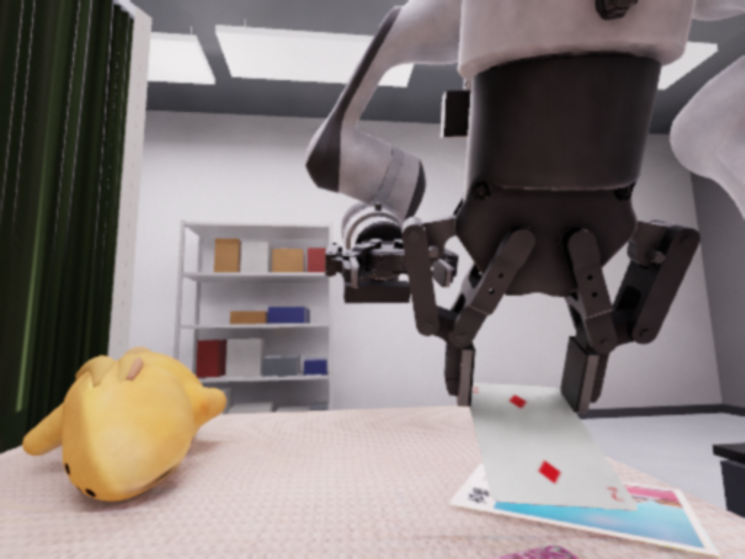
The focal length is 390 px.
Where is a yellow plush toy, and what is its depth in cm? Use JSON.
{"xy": [117, 422], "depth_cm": 26.9}
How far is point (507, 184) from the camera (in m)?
0.164
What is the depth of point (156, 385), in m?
0.302
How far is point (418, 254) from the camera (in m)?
0.191
